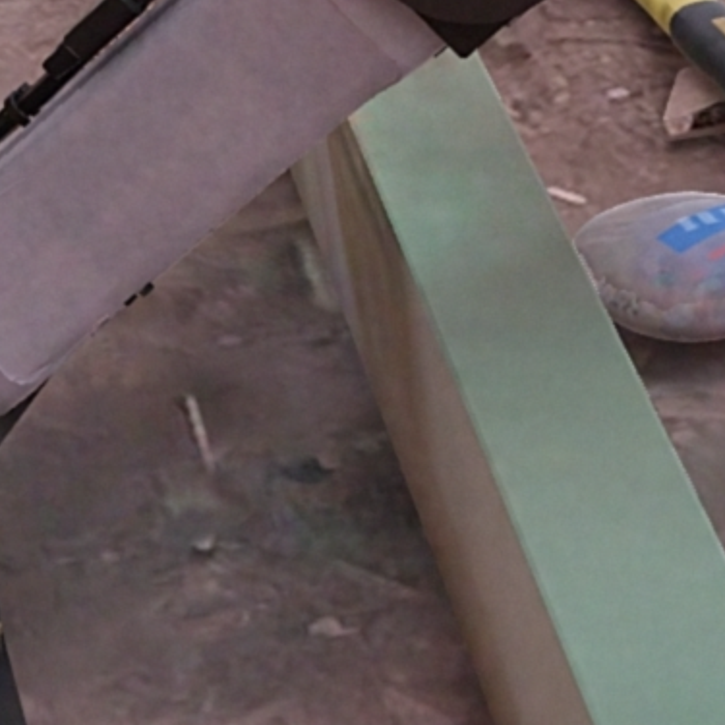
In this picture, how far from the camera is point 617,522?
Roughly 103.7cm
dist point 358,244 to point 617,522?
Roughly 27.7cm
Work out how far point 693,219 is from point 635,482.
Roughly 28.9cm
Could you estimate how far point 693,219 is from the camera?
Roughly 132.8cm
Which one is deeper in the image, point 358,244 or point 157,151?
Point 358,244
